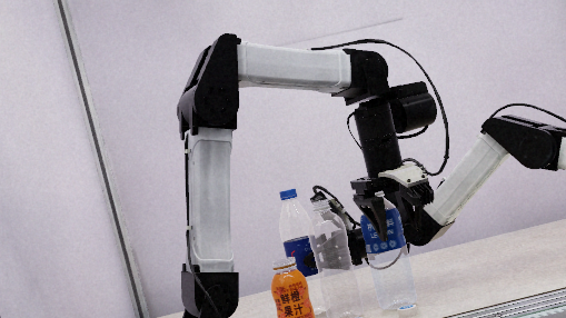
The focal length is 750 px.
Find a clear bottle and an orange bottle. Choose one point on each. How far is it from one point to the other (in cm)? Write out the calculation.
Clear bottle: pixel (341, 277), depth ≈ 122.7 cm
Orange bottle: pixel (286, 281), depth ≈ 121.8 cm
Offset in the image plane ≈ 9.1 cm
Depth offset = 122.7 - 121.8 = 0.9 cm
Distance = √(offset in the image plane² + depth offset²) = √(9.1² + 0.9²) = 9.1 cm
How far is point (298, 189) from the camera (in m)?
1.81
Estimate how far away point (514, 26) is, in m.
1.82
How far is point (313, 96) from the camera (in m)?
1.79
